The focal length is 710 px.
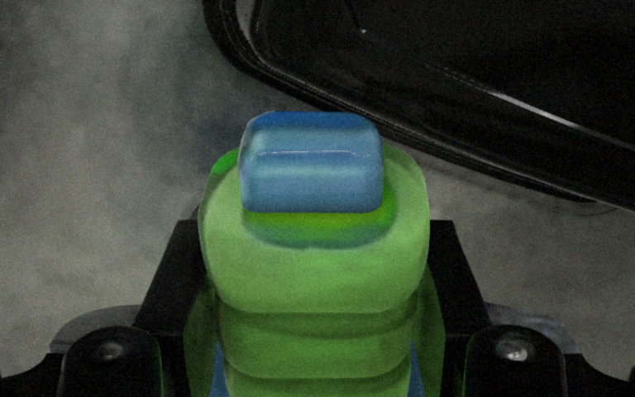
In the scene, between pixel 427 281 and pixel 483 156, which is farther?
pixel 483 156

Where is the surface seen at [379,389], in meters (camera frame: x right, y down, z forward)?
(0.011, 0.034, 0.124)

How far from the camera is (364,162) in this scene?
98mm

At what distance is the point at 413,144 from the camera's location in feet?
0.95

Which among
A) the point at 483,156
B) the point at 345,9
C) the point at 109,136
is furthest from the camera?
the point at 109,136

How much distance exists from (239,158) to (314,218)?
0.046 ft

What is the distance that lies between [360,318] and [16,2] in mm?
196

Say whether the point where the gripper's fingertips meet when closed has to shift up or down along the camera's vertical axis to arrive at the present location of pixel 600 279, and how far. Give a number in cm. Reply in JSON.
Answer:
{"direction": "down", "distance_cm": 2.6}

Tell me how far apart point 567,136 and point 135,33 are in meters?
0.16

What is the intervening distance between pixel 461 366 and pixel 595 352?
0.950 feet

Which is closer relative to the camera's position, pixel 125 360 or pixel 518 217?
pixel 125 360

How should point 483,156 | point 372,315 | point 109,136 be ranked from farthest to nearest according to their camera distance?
point 109,136
point 483,156
point 372,315

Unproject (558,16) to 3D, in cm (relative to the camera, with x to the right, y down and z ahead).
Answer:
(7.9, -5.9, 23.0)

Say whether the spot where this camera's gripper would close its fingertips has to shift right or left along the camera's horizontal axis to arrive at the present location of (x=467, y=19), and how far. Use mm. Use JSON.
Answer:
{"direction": "right", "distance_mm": 49}

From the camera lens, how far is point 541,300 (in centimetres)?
33.7

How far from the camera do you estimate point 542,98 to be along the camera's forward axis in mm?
242

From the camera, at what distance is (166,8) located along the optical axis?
0.841 feet

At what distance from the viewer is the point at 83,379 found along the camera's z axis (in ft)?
0.27

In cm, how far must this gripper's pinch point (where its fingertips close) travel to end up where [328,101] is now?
14.1

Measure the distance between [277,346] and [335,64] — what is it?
129 millimetres

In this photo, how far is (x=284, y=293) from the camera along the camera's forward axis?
0.352 ft

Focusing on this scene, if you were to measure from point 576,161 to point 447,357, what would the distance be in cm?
17.5

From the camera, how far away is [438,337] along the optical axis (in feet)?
0.34

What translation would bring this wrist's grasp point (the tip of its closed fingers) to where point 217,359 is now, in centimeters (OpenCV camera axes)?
(-2.4, 2.7, 4.0)

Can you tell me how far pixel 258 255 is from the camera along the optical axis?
10.3cm

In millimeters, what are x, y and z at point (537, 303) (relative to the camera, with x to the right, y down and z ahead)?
(105, 50, 337)
